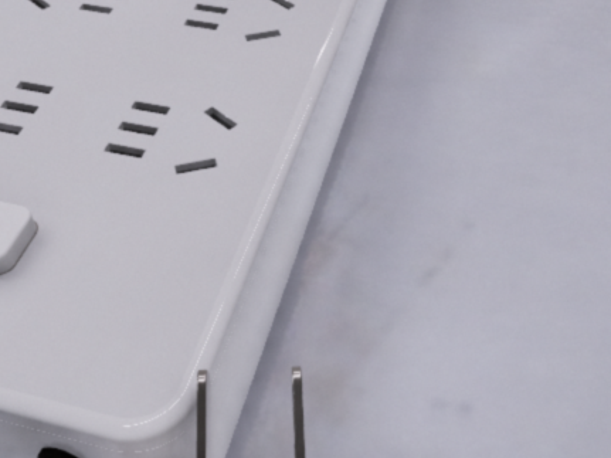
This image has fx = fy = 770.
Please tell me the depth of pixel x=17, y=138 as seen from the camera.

The estimated depth of pixel x=17, y=138 from the camera is 5.7 in.

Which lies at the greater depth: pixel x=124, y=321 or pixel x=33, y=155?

In terms of distance to the camera, between pixel x=124, y=321 and pixel x=33, y=155 the larger belongs to pixel x=33, y=155.

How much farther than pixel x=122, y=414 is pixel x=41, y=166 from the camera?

The camera's distance to pixel x=41, y=166 is greater than its distance to pixel x=122, y=414 by 1.3 in.

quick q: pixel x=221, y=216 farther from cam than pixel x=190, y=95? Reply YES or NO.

NO

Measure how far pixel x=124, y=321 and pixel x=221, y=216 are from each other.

As the crow flies, pixel x=124, y=321 to pixel x=221, y=216 is 1.0 in.

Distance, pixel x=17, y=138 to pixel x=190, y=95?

The vector from pixel x=17, y=138 to pixel x=190, y=95 has a length of 1.3 in.

